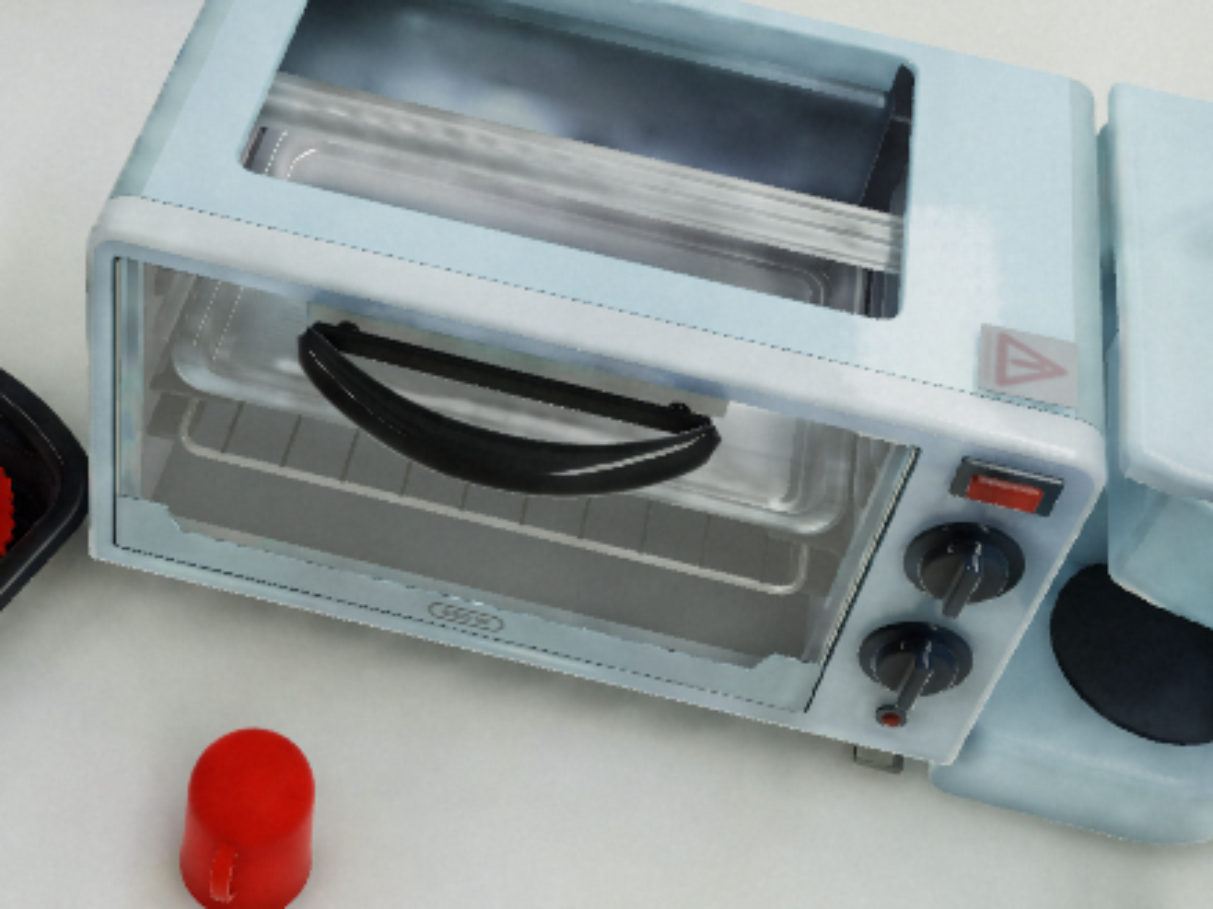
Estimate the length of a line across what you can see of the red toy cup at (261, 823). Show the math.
True span: about 4.0 cm
Edge pixels: (185, 820), (312, 826)
Span in pixels = sqrt((312 - 185)^2 + (826 - 820)^2) = 127 px
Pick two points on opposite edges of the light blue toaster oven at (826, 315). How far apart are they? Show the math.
True span: about 24.7 cm
Edge pixels: (731, 712), (893, 36)
Span in pixels = sqrt((893 - 731)^2 + (712 - 36)^2) = 695 px
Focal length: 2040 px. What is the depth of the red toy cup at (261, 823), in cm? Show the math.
Distance from the camera = focal length * true span / span in pixels = 2040 * 4.0 / 127 = 64.3 cm
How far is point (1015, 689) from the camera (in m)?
0.736
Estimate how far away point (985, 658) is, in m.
0.677
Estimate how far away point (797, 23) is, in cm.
73.5
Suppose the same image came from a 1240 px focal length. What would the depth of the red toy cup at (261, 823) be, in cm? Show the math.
Distance from the camera = focal length * true span / span in pixels = 1240 * 4.0 / 127 = 39.1 cm
